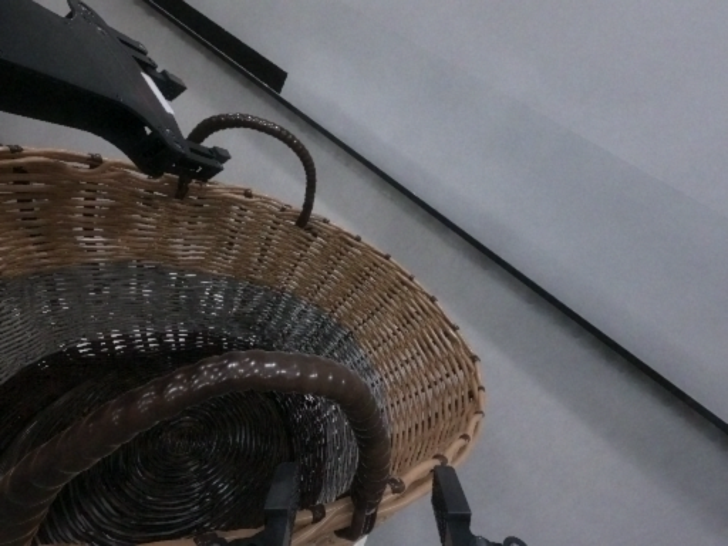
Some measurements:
lens-to-point [312, 407] distance: 17.3 in.
point [141, 248] range from camera: 12.3 in.
sensor-to-point [597, 401] distance: 18.3 in.
